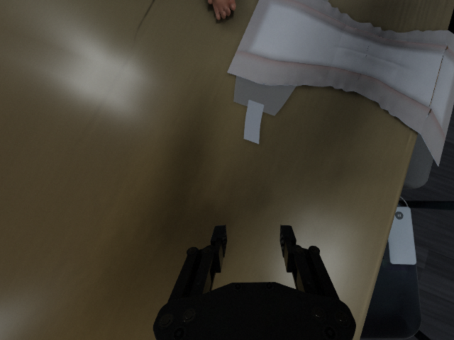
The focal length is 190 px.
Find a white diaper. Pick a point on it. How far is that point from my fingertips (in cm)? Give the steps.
Where the fingertips would meet: at (253, 232), depth ≈ 15.5 cm
White diaper: at (391, 59), depth ≈ 25.0 cm
Ahead = object depth − fingertip depth = 25.0 − 15.5 = 9.5 cm
Right of the fingertips ≈ 18.6 cm
Down from the fingertips ≈ -20.0 cm
Distance = √(ahead² + right² + down²) = √(9.5² + 18.6² + (-20.0)²) = 28.9 cm
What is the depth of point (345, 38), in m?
0.26
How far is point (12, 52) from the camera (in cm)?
27.2
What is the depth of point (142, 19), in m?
0.28
